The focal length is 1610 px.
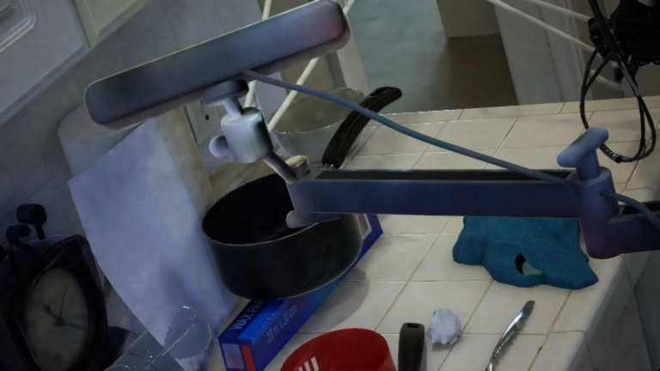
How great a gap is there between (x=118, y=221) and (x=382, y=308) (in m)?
0.330

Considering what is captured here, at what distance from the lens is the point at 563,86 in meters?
3.465

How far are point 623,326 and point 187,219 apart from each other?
533 millimetres

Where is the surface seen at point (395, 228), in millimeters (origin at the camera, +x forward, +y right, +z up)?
(2089, 85, -56)

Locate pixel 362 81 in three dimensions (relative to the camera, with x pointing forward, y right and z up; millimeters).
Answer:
(2652, 53, 172)

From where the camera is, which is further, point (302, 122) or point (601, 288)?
point (302, 122)

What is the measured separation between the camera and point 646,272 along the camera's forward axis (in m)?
1.979

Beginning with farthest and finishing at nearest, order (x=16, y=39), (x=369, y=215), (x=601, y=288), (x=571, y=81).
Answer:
(x=571, y=81)
(x=369, y=215)
(x=601, y=288)
(x=16, y=39)

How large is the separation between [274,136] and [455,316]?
0.599 metres

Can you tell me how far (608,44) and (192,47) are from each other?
0.546 metres

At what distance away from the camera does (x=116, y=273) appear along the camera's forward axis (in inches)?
72.91

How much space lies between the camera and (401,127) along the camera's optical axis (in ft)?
3.230

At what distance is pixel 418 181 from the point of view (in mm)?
1020

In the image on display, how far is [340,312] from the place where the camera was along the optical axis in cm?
193.7

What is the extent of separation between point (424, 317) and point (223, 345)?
9.22 inches

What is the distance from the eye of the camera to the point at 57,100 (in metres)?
1.974

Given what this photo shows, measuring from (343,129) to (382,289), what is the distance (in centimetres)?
21.1

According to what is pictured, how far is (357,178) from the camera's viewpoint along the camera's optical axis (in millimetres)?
1054

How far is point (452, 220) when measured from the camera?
206.7cm

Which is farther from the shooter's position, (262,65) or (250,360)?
(250,360)

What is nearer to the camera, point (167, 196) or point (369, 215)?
point (167, 196)

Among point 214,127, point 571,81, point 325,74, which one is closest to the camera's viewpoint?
point 214,127

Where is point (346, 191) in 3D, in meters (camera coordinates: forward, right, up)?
(1.058, 0.011, -0.004)
